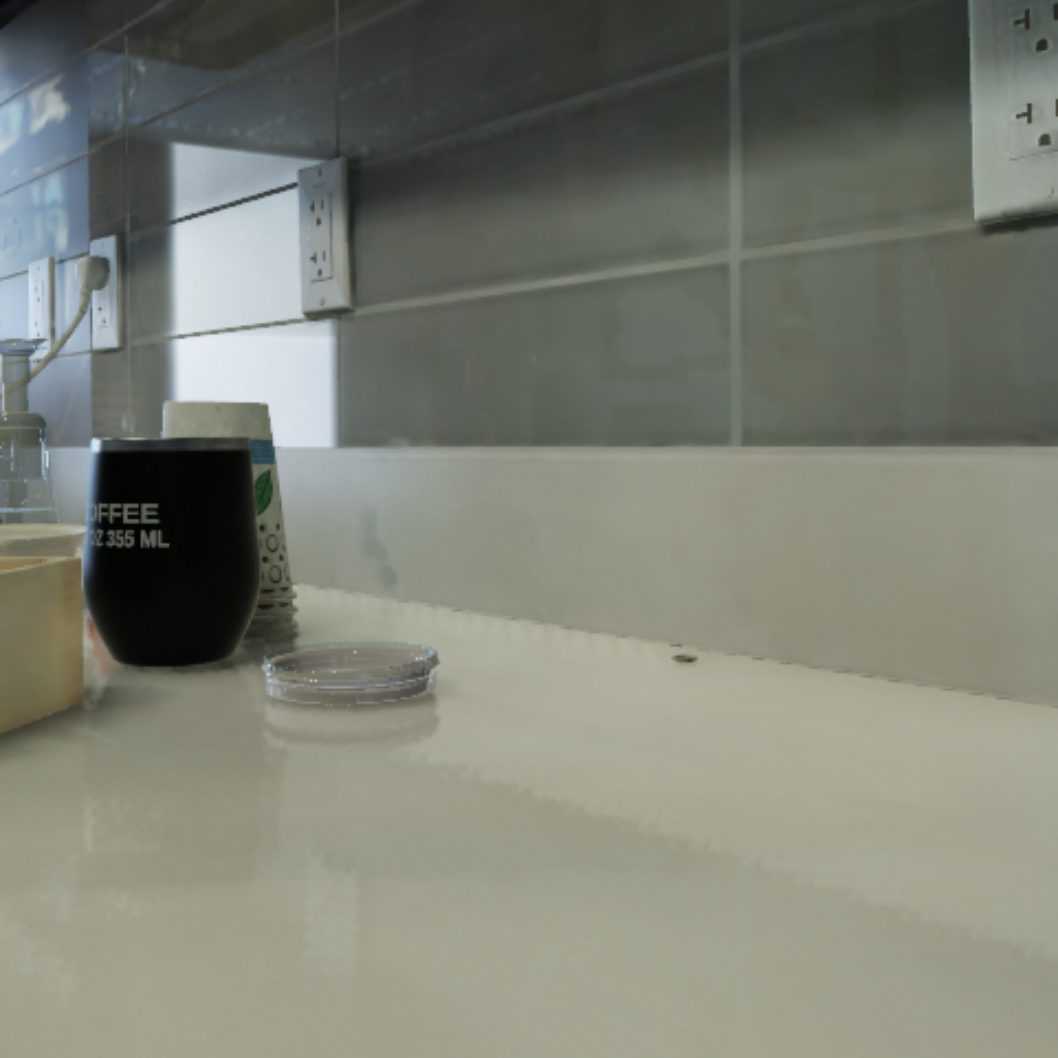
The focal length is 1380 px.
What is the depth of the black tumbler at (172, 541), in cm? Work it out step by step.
True span ≈ 11.4 cm
Edges: (172, 438), (172, 668)
Span in pixels = 668 − 438 = 230 px
Depth = focal length × true span ÷ span in pixels = 1380 × 11.4 ÷ 230 = 68.4 cm
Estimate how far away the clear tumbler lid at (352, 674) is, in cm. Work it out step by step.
True span ≈ 7.5 cm
Edges: (266, 674), (435, 674)
Span in pixels = 435 − 266 = 169 px
Depth = focal length × true span ÷ span in pixels = 1380 × 7.5 ÷ 169 = 61.2 cm
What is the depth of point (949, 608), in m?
0.611
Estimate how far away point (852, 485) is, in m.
0.653
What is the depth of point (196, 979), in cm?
29.3
